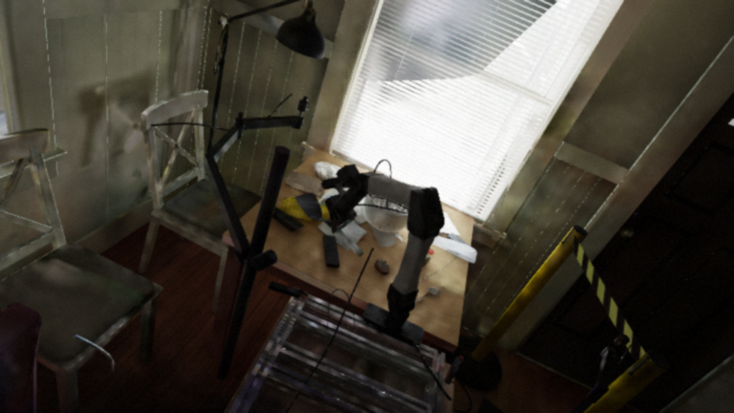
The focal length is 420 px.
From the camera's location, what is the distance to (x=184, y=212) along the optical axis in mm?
1878

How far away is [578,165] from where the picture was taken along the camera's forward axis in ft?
6.374

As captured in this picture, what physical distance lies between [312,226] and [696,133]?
1.641 meters

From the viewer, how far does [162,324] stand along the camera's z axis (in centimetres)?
194.7

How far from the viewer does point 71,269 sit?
4.788 ft

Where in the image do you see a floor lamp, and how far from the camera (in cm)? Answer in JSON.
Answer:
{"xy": [291, 36], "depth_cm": 177.2}

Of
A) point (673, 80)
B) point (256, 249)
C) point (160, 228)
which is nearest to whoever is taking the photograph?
point (256, 249)

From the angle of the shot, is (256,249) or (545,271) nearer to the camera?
(256,249)

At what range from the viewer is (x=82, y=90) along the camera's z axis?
5.388 ft

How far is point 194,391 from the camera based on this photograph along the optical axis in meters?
1.749

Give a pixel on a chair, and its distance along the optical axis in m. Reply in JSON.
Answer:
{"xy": [18, 146], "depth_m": 1.319}

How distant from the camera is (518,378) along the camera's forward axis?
238.5 cm

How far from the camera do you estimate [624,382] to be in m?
1.312

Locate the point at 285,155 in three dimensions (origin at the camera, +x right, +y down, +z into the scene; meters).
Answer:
(-0.146, -0.092, 0.751)

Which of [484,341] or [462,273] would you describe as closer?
[462,273]

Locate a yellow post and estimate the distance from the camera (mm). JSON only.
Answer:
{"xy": [476, 371], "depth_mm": 2267}

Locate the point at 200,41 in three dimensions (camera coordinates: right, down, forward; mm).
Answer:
(-866, -856, 2175)

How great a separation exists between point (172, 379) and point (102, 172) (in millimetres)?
989

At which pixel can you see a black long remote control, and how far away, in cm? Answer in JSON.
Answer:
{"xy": [332, 246], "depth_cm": 159.7}

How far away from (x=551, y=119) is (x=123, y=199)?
2.144 meters

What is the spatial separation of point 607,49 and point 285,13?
1.447 metres
